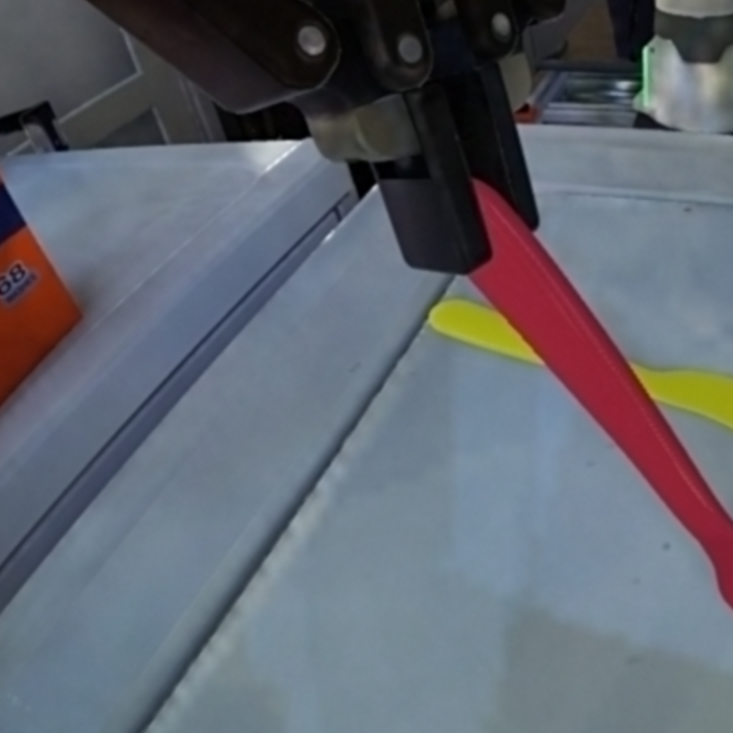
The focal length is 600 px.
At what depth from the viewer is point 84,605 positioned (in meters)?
0.202

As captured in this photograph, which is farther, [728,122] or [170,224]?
[728,122]

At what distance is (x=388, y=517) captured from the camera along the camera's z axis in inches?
7.79

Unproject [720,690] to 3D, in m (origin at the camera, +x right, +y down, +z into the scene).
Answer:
(0.088, 0.089, 0.122)

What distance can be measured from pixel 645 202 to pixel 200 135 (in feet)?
4.272

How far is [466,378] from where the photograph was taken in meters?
0.233

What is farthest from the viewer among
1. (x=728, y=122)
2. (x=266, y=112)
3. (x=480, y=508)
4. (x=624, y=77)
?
(x=266, y=112)

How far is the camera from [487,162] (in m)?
0.114

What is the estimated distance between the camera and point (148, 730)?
0.162m

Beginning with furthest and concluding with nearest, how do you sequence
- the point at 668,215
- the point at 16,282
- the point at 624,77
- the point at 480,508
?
the point at 624,77 > the point at 16,282 > the point at 668,215 > the point at 480,508

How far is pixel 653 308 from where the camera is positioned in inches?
8.91

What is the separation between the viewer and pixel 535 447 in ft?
0.652

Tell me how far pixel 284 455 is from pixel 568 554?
0.115 m

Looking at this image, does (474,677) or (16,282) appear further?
(16,282)

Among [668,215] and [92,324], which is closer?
[668,215]

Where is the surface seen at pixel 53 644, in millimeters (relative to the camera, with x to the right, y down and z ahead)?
(-118, 109, 191)

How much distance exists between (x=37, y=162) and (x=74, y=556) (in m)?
0.659

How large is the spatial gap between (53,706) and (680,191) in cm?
37.4

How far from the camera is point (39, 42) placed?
3.113ft

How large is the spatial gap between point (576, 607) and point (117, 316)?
0.287m

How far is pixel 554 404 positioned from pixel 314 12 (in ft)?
0.542

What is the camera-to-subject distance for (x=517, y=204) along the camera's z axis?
11.4 centimetres

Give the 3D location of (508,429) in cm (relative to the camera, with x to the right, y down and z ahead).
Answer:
(5.0, 2.3, 20.8)
